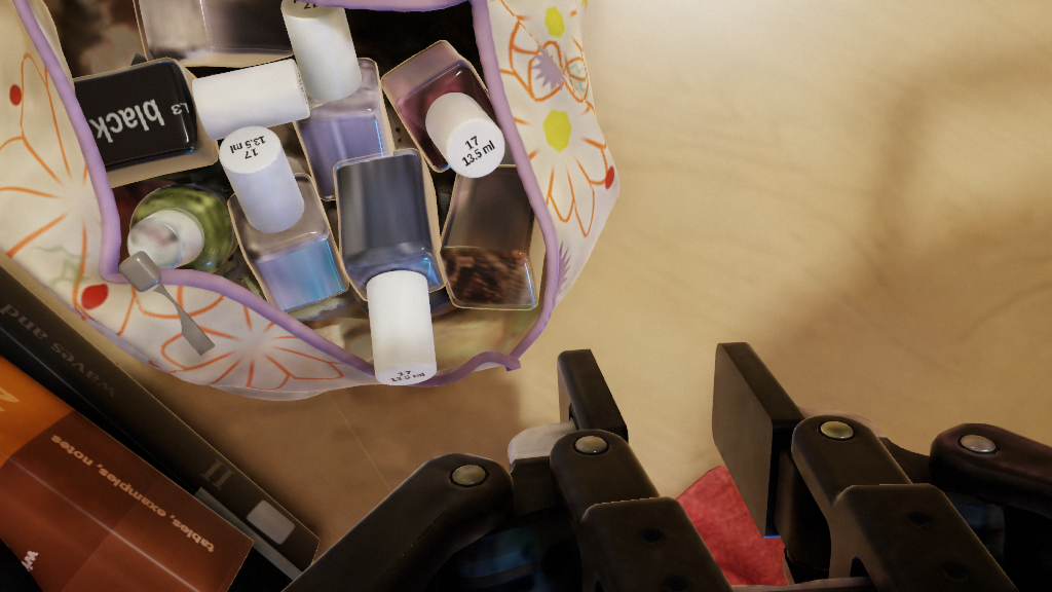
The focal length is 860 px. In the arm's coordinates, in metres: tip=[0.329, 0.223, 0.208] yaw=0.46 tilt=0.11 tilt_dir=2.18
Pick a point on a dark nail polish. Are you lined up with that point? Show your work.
Dark nail polish: pixel (403, 236)
Going straight down, the gripper lands at: (579, 259)
Error right in the picture ≈ -0.056 m
Error up in the picture ≈ 0.024 m
Picture right, in the arm's axes = (cos(yaw), sin(yaw)) = (cos(0.46), sin(0.46)) = (0.896, 0.444)
Picture up, in the arm's axes = (-sin(yaw), cos(yaw)) = (-0.444, 0.896)
Move = error right × picture right + error up × picture up = -0.056 × (0.896, 0.444) + 0.024 × (-0.444, 0.896) = (-0.061, -0.003) m
Goal = tip + move = (0.329, 0.223) + (-0.061, -0.003) = (0.268, 0.220) m
Length of the move = √((-0.061)² + (-0.003)²) = 0.061 m
Lined up (within 0.02 m)? 0.061 ≥ 0.02, so no
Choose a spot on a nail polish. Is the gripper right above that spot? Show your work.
Nail polish: pixel (271, 230)
Going straight down, the gripper lands at: (579, 259)
Error right in the picture ≈ -0.095 m
Error up in the picture ≈ 0.026 m
Picture right, in the arm's axes = (cos(yaw), sin(yaw)) = (cos(0.46), sin(0.46)) = (0.896, 0.444)
Picture up, in the arm's axes = (-sin(yaw), cos(yaw)) = (-0.444, 0.896)
Move = error right × picture right + error up × picture up = -0.095 × (0.896, 0.444) + 0.026 × (-0.444, 0.896) = (-0.097, -0.019) m
Goal = tip + move = (0.329, 0.223) + (-0.097, -0.019) = (0.232, 0.204) m
Length of the move = √((-0.097)² + (-0.019)²) = 0.099 m
Lined up (within 0.02 m)? 0.099 ≥ 0.02, so no
